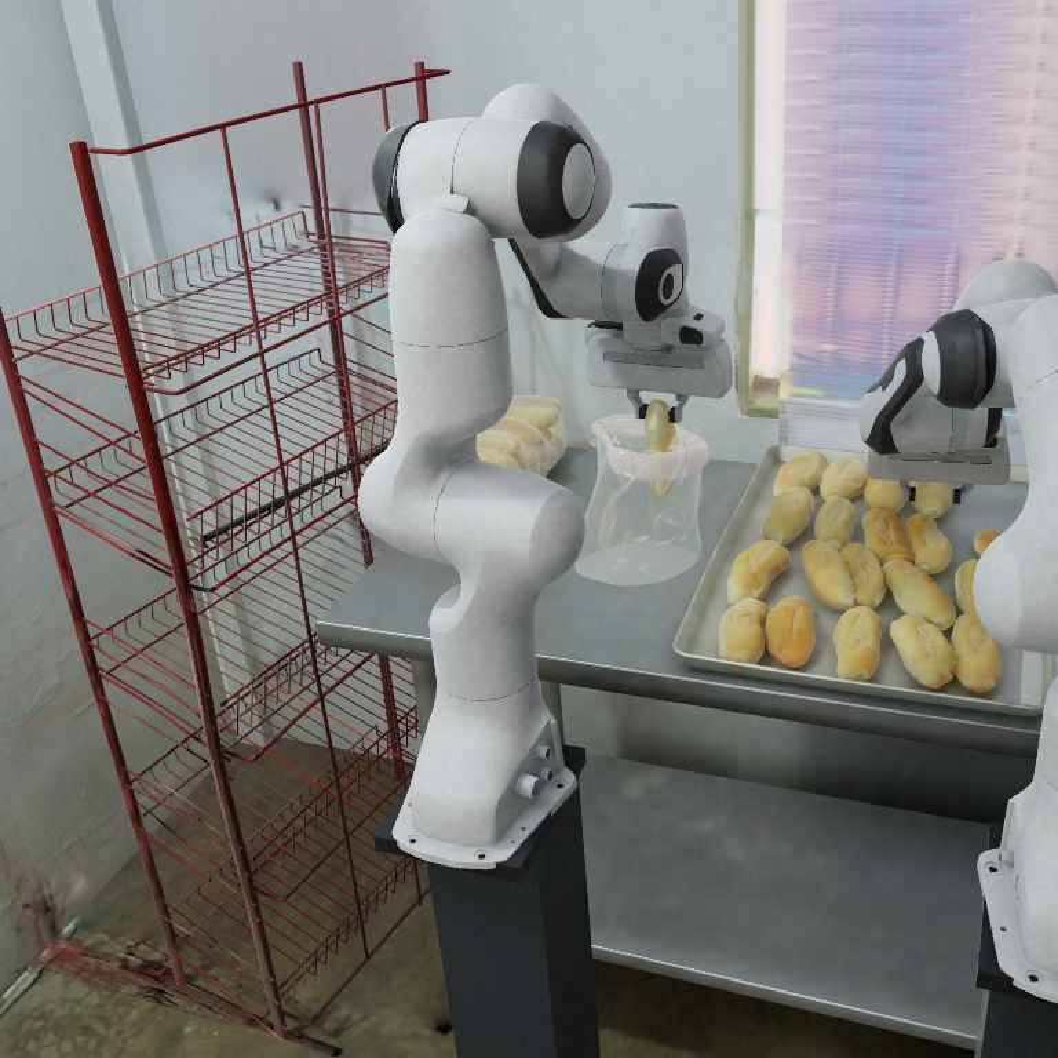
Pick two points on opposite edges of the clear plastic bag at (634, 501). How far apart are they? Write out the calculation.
Actual size ≈ 15.2 cm
Edge pixels: (592, 496), (698, 509)
Size in the image = √((698 − 592)² + (509 − 496)²) = 107 px
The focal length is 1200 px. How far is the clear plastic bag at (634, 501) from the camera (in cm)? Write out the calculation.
Depth = focal length × actual size ÷ size in the image = 1200 × 15.2 ÷ 107 = 170.5 cm
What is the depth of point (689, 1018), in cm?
216.0
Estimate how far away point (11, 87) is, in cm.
212.5
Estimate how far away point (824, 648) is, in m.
1.559
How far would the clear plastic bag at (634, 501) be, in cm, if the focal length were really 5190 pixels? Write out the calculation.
Depth = focal length × actual size ÷ size in the image = 5190 × 15.2 ÷ 107 = 737.3 cm
